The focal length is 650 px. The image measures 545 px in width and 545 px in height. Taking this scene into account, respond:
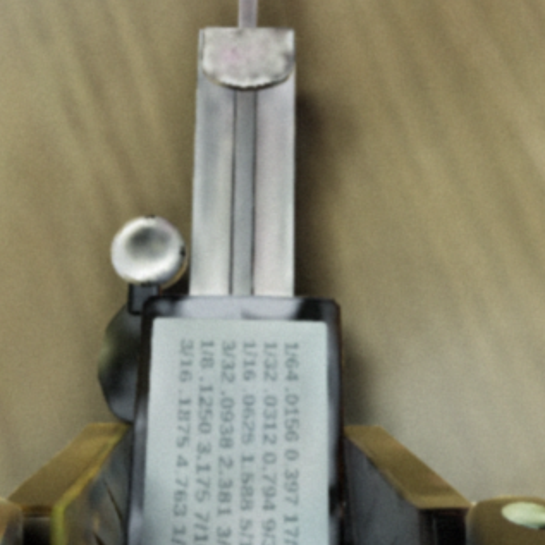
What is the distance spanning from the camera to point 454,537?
0.065 meters

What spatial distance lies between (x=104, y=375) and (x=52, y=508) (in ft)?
0.108

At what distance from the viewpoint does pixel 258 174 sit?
4.01 inches

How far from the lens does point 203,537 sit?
3.57 inches

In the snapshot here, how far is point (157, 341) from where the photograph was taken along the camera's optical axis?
94 mm

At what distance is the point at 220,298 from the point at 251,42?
0.041 meters

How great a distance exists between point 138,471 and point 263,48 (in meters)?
0.067

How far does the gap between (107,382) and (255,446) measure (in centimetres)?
2.4

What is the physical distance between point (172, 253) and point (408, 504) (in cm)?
4.9

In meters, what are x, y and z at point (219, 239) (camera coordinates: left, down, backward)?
(0.008, -0.005, -0.100)

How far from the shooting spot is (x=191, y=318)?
9.5cm

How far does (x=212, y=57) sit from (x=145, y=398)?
5.4cm

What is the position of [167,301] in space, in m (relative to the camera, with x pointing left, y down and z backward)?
(0.016, 0.004, -0.097)

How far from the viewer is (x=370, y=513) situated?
0.084 metres

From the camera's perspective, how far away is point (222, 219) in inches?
3.95

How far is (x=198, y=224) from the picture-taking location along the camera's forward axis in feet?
0.328

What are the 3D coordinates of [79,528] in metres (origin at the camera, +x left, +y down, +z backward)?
(0.021, 0.027, -0.069)

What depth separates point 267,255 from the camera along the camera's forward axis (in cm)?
10.0
